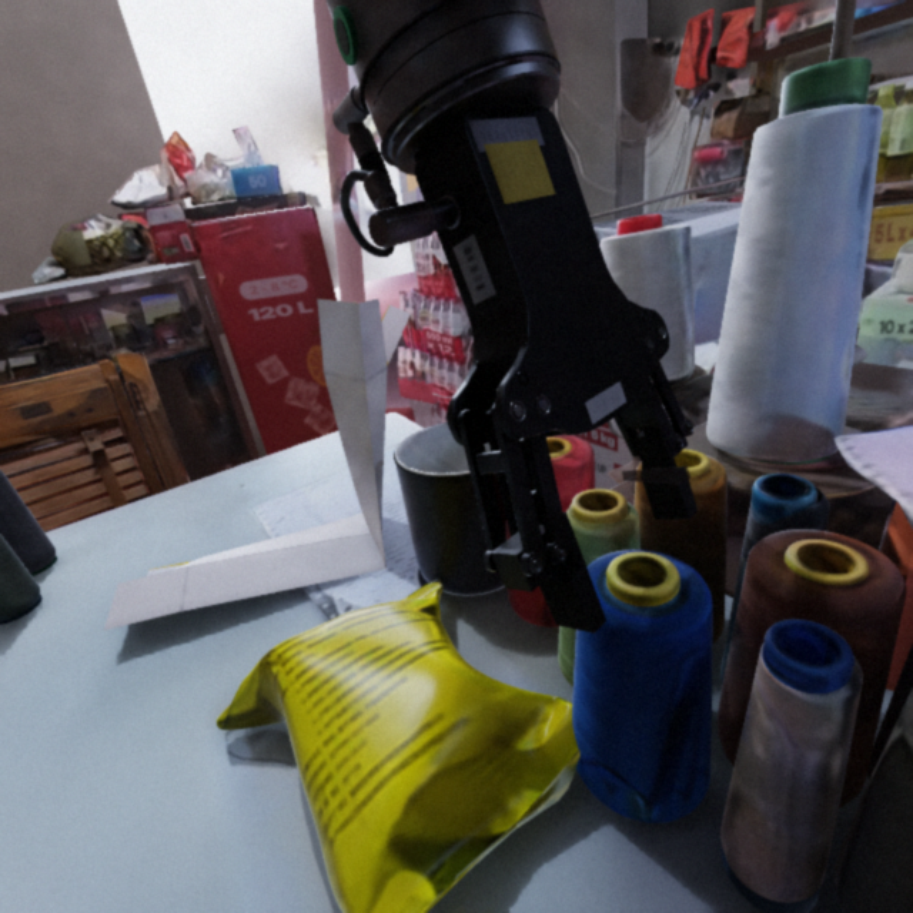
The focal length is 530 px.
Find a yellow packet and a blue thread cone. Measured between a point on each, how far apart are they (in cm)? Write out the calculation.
Yellow packet: at (448, 775), depth ≈ 20.6 cm
Blue thread cone: at (639, 723), depth ≈ 19.0 cm
Offset in the image plane ≈ 7.4 cm
Depth offset = 20.6 - 19.0 = 1.6 cm
Total distance = sqrt(offset in the image plane^2 + depth offset^2) = sqrt(7.4^2 + 1.6^2) = 7.6 cm
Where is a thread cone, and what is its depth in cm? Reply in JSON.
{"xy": [785, 872], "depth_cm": 17.2}
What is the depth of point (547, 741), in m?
0.229
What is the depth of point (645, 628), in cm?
17.6
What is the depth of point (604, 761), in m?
0.207
